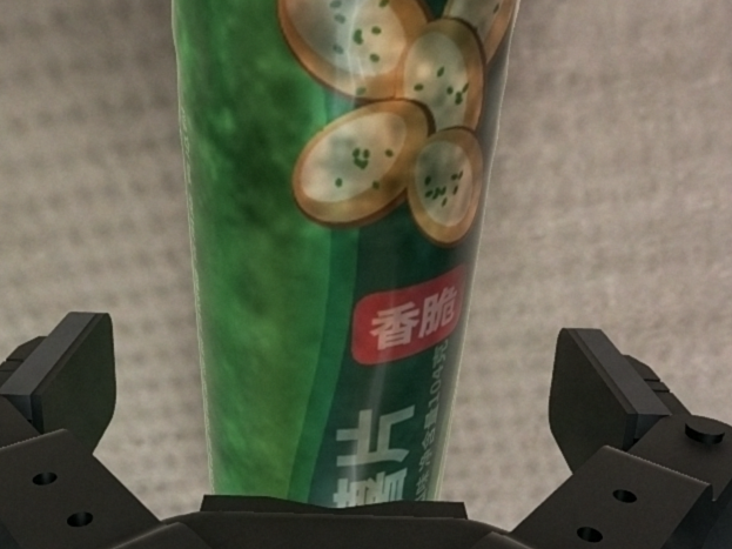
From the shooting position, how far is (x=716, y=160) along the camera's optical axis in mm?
216

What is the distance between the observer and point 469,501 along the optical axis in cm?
28.7

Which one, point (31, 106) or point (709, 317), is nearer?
point (31, 106)

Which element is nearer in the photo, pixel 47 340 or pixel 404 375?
pixel 47 340

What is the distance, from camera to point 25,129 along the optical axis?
20.6cm

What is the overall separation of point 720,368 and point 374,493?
132 millimetres

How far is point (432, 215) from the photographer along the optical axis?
15.1cm

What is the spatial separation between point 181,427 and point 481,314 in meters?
0.108

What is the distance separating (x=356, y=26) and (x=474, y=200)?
0.048 meters

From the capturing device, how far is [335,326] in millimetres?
158

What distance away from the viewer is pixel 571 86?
203mm

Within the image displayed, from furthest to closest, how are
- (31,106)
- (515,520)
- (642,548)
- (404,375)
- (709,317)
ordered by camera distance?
(515,520)
(709,317)
(31,106)
(404,375)
(642,548)

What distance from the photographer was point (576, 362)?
0.141 m

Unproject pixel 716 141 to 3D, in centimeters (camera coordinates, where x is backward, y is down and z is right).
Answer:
(-21.3, -3.5, 9.3)

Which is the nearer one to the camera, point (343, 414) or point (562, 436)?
point (562, 436)

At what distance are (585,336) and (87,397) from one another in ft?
0.292

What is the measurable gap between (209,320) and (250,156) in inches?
1.86

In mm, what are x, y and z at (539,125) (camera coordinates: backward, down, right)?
(-209, -39, 46)

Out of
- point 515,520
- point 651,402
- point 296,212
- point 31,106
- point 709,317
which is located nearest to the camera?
point 651,402

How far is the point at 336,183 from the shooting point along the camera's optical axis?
0.463 feet

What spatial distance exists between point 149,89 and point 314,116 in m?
0.084

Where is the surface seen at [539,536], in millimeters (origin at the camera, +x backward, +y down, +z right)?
(-77, 26, 17)

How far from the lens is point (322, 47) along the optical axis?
5.03 inches
